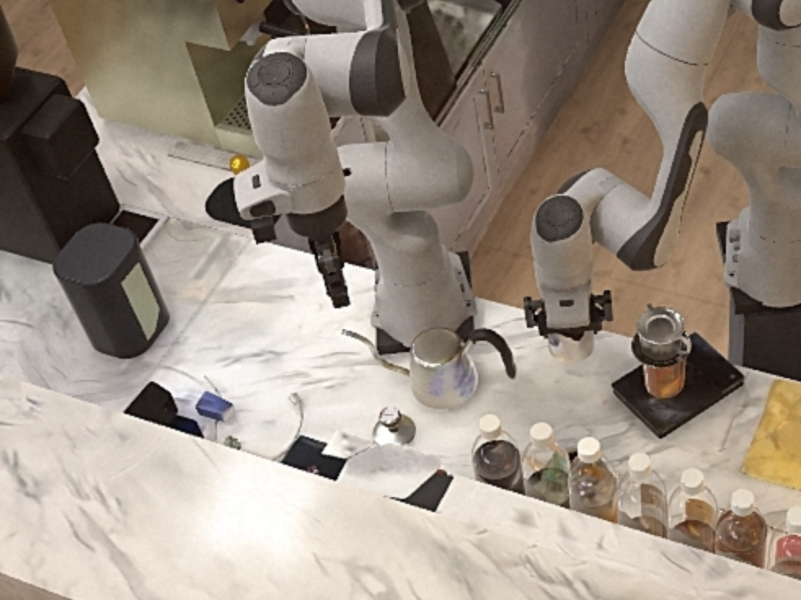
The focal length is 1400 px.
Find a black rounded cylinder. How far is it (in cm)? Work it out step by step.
Position in the image: (128, 299)
Edges: (81, 229), (145, 352)
Apparent size = √((145 - 81)² + (352 - 229)²) = 139 px
Actual size ≈ 23.9 cm
Depth = focal length × actual size / apparent size = 1400 × 23.9 / 139 = 240.7 cm
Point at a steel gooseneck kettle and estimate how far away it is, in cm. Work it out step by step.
Position in the image: (447, 356)
Edges: (428, 329), (430, 407)
Apparent size = √((430 - 428)² + (407 - 329)²) = 78 px
Actual size ≈ 13.0 cm
Depth = focal length × actual size / apparent size = 1400 × 13.0 / 78 = 233.3 cm
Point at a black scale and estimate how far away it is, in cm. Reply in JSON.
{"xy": [703, 367], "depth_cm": 232.4}
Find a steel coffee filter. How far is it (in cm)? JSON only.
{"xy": [672, 351], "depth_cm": 220.0}
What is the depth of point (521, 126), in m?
3.78
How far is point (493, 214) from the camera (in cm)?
378.5
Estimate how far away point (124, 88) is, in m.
2.79
